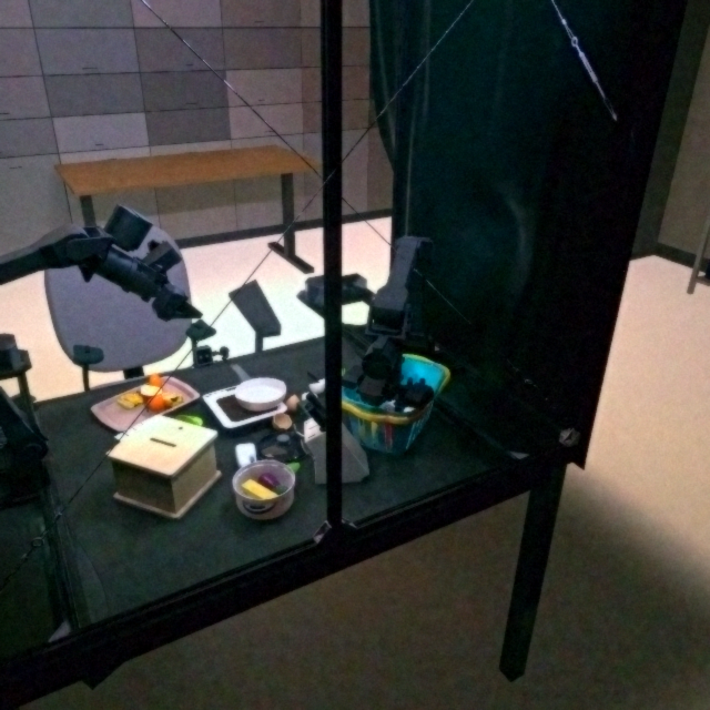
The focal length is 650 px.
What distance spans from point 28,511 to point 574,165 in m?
1.23

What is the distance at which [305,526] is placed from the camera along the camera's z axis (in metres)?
1.19

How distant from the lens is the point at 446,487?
126.3 cm

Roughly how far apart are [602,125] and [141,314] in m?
1.59

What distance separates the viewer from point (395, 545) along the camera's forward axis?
126.6cm

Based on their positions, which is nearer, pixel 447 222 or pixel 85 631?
pixel 85 631

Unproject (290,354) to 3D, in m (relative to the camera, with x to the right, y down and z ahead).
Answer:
(-0.178, -0.002, 1.781)

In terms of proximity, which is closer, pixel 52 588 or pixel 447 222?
pixel 52 588

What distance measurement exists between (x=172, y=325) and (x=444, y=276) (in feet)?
3.40

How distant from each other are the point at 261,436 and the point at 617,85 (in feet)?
3.22

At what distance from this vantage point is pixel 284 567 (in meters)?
1.10

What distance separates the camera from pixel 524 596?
5.261 ft

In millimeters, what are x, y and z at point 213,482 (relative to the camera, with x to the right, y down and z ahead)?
(-281, 252, 1287)

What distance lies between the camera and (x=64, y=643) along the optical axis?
0.94 metres

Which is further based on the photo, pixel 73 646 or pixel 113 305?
pixel 113 305

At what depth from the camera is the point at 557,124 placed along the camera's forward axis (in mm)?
1270

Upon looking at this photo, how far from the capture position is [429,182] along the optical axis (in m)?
1.68

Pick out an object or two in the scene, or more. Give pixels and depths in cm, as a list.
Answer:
- toy frying pan [253,393]: 152.6 cm
- white toy stove [222,403]: 149.5 cm
- round container [257,513]: 115.7 cm
